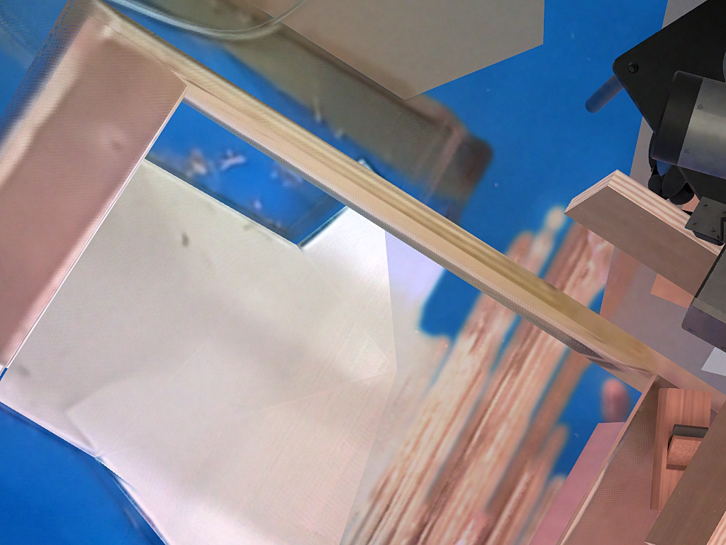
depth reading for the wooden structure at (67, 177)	1.3 meters.
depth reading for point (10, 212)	1.3 meters.
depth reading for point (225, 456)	1.8 meters.
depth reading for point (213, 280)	1.8 meters.
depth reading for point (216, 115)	1.4 meters.
